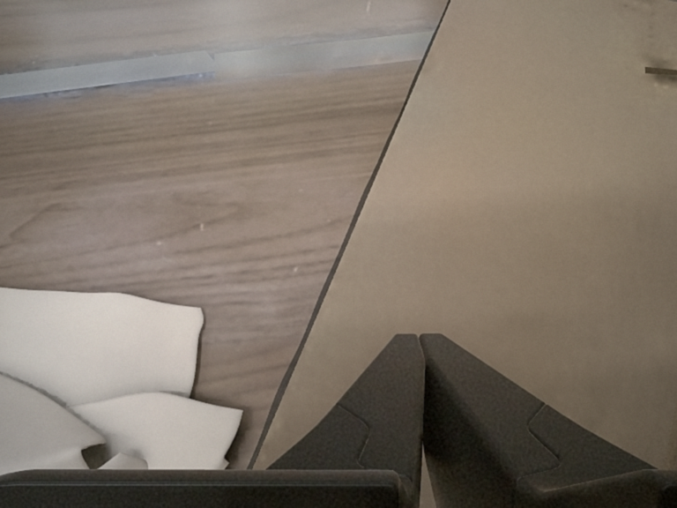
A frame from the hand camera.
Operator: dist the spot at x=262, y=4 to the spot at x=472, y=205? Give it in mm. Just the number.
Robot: 231
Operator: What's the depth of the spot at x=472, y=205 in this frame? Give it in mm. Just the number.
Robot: 172
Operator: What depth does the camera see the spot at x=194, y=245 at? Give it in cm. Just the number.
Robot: 29.5
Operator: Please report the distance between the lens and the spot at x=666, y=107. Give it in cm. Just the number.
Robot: 18.4
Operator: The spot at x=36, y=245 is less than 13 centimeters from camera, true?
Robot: Nope.
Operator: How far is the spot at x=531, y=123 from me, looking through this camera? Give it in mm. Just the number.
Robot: 183
